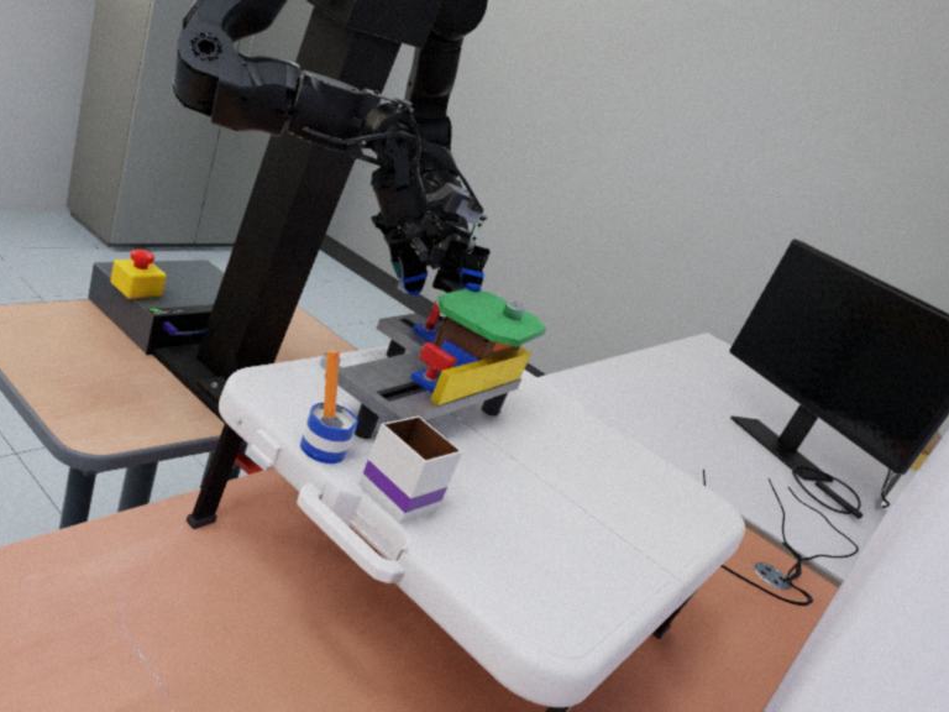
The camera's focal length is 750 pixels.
Q1. Figure out whether the striped cylindrical container or the board at 483,308 is nearer the camera.
Options: the board | the striped cylindrical container
A1. the striped cylindrical container

Q2. How much jaw opening does the emergency stop box at 143,279 require?
Options: 184mm | 91mm
A2. 91mm

Q3. Please work out how wide the box at 403,446 is.
Options: 84mm | 179mm | 380mm | 807mm
A3. 84mm

Q4. I need the actual distance from the jig at 408,378 to the orange rod at 329,417, not the on-screen one.
Options: 690mm | 235mm | 403mm | 137mm
A4. 137mm

